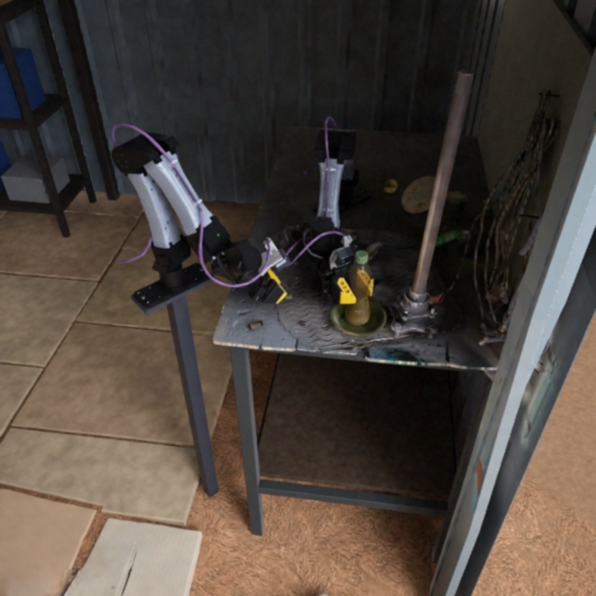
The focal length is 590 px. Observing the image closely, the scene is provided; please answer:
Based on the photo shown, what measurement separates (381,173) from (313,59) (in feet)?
4.395

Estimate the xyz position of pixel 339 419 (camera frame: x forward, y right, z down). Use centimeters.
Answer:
(206.4, 14.6, 42.8)

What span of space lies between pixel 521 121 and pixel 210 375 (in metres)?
1.635

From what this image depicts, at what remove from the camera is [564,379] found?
1.131m

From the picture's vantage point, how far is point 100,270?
10.378 feet

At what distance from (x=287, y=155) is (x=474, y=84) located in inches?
39.91

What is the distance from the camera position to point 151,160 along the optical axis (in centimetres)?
123.8

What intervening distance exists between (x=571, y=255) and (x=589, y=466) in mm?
1679

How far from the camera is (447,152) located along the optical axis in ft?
3.659

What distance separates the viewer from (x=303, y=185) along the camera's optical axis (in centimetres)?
194.4

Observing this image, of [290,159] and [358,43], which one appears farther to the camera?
[358,43]

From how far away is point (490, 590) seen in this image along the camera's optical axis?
6.475ft

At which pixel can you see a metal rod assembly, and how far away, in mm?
[424,317], 1396 mm

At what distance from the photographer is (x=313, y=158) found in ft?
6.852

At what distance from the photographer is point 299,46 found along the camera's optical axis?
9.862 ft

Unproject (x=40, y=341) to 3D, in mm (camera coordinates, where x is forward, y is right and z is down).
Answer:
(2751, -1207, 206)

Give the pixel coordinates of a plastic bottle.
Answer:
(358,282)

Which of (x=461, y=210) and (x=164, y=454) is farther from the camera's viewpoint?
(x=164, y=454)

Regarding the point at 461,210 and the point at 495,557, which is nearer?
the point at 461,210
